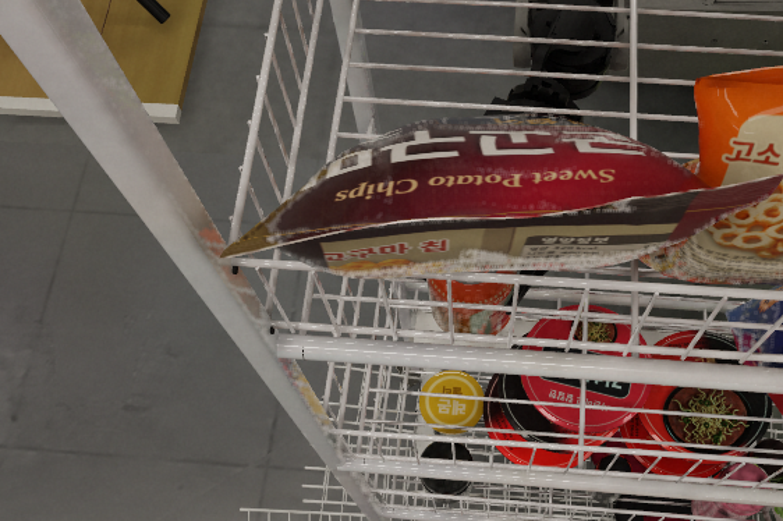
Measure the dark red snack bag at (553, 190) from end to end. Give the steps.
Actual span ~ 15.1 cm
Edge pixels: (281, 204), (781, 180)
Span in pixels = sqrt((781 - 281)**2 + (204 - 180)**2) = 501 px
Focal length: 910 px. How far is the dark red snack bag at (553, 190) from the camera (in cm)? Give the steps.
Depth = focal length * actual span / span in pixels = 910 * 15.1 / 501 = 27.4 cm
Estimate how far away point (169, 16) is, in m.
1.64
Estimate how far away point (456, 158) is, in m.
0.30
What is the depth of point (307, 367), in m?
1.40
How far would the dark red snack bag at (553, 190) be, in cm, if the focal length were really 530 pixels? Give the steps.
Depth = focal length * actual span / span in pixels = 530 * 15.1 / 501 = 16.0 cm
